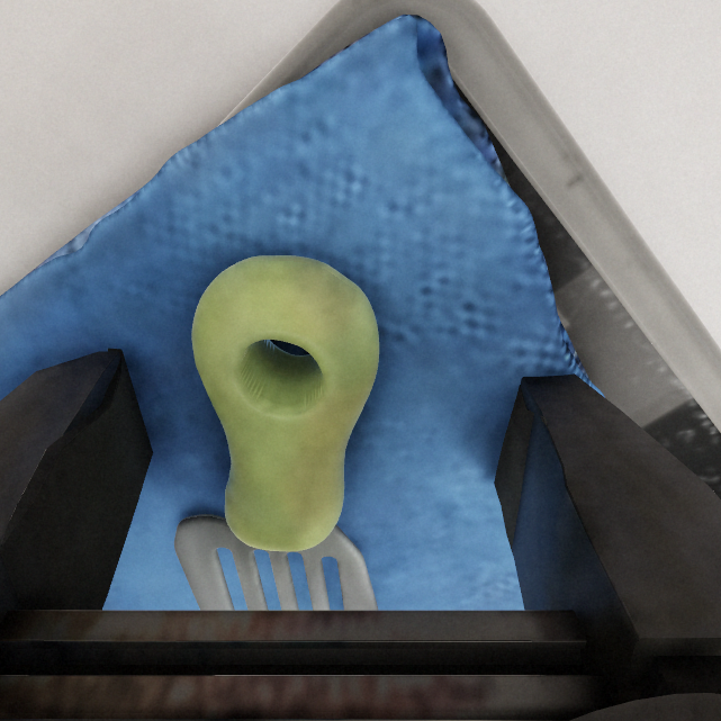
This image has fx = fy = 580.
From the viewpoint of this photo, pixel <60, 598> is 6.3cm away.
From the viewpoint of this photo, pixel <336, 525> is 9.8cm away.
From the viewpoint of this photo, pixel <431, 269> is 7.7cm away.
